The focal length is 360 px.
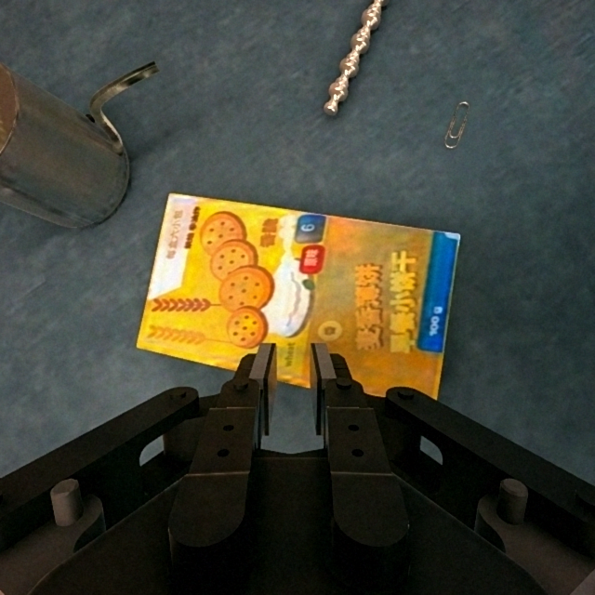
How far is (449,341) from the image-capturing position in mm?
202

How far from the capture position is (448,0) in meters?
0.22

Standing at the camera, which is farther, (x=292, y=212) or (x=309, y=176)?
(x=309, y=176)

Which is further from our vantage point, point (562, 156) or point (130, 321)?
point (130, 321)

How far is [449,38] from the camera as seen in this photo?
216 mm

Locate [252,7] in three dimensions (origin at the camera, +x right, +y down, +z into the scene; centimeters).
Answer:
(-3.0, -19.2, 24.2)

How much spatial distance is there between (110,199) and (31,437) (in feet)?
0.56

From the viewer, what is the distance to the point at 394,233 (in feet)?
0.58

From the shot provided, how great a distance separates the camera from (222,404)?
10.5 centimetres

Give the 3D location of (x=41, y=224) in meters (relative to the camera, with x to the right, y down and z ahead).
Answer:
(-0.182, -0.052, 0.259)

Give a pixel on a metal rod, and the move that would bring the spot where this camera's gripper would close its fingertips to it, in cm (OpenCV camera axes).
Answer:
(370, 19), offset (4.5, -19.6, 6.1)

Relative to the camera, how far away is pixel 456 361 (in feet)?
0.66

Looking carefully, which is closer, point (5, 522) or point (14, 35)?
point (5, 522)

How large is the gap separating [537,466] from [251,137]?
224mm

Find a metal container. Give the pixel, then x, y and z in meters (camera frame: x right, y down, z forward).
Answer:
(46, 158), at (-0.132, -0.073, 0.191)

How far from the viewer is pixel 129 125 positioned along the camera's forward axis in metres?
0.25

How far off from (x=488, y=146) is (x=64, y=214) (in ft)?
0.84

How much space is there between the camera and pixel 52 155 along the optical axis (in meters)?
0.19

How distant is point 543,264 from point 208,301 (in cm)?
18.1
